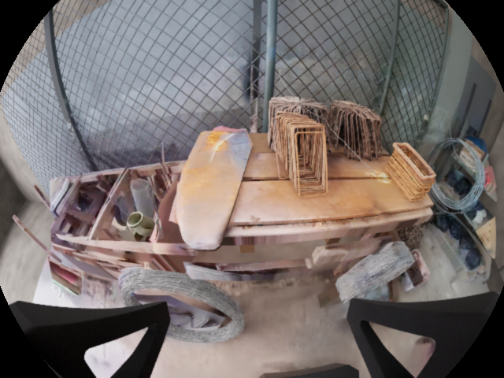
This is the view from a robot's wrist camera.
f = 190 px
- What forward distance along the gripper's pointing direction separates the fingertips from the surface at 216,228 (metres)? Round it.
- 0.37m
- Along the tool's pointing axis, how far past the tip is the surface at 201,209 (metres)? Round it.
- 0.42m
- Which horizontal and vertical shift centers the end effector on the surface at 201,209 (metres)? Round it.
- left by 0.14m, up by 0.02m
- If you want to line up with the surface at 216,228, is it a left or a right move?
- left
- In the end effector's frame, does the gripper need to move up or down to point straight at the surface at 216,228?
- down
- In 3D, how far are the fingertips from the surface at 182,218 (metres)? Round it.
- 0.45m
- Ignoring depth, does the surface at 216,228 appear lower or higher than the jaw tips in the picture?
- higher
